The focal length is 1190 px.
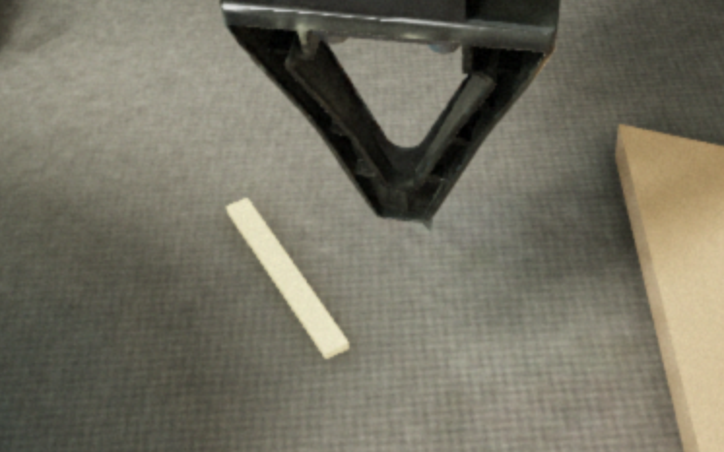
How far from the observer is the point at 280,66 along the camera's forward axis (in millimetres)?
239

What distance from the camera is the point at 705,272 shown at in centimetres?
34.4

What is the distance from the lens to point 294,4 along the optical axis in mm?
216

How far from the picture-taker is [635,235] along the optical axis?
0.373 meters

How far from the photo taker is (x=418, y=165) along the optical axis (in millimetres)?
267

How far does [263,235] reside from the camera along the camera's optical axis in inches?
15.08

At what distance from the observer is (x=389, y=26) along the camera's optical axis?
214 mm

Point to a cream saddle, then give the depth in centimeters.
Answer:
(303, 293), 36.4 centimeters

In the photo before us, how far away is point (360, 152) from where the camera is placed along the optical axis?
25.8cm

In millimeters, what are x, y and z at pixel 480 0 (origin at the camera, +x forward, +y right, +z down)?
(216, 22, -41)

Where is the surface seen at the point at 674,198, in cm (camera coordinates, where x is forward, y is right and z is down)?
(36.6, 9.7, -0.8)
